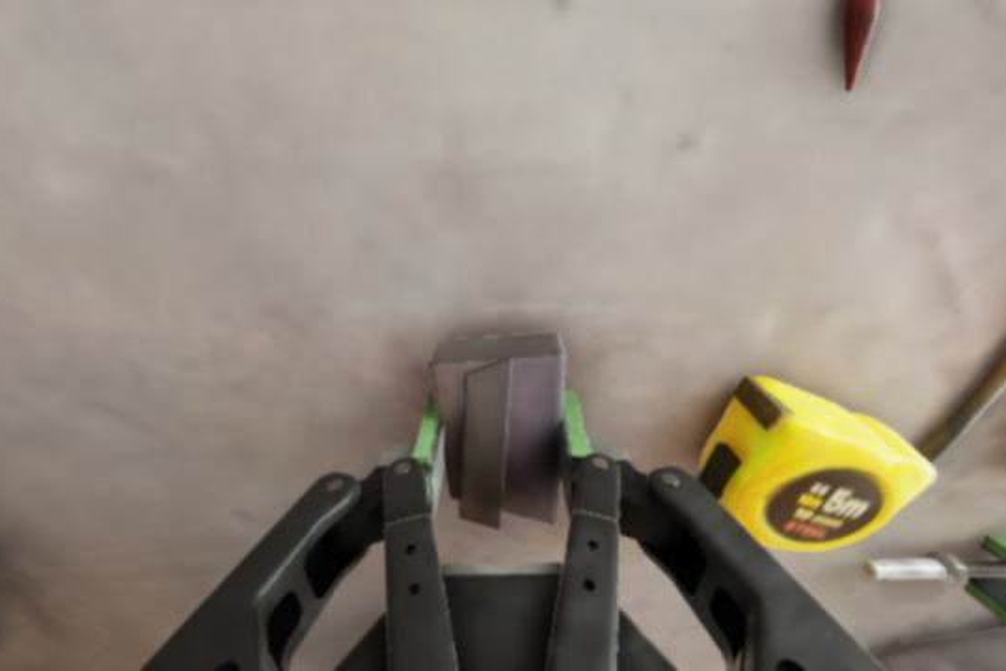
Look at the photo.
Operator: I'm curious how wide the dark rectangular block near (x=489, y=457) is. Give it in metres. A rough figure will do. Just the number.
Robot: 0.04
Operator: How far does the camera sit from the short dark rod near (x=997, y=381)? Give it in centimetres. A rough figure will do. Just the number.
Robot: 15
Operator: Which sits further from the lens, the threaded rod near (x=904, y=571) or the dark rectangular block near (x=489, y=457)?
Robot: threaded rod
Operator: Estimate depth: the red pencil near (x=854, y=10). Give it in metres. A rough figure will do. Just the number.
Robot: 0.10
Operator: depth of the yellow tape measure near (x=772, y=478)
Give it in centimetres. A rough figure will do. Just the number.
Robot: 14
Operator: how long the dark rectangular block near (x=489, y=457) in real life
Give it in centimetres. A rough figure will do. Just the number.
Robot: 7
